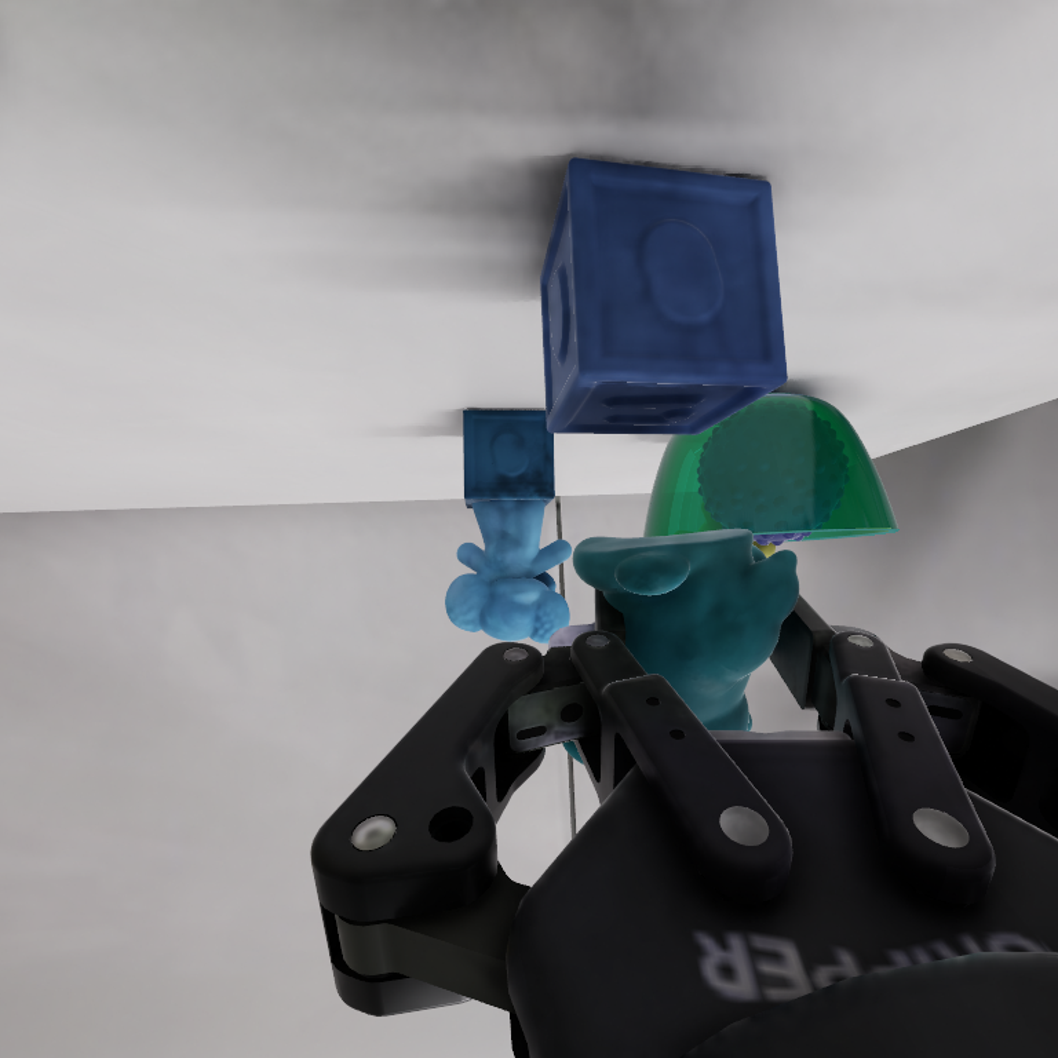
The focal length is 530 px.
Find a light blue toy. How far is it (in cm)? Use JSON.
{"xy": [521, 608], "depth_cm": 32.0}
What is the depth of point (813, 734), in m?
0.094
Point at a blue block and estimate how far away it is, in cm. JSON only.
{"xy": [631, 280], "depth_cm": 12.7}
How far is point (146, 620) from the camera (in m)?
0.648
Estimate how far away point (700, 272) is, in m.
0.130
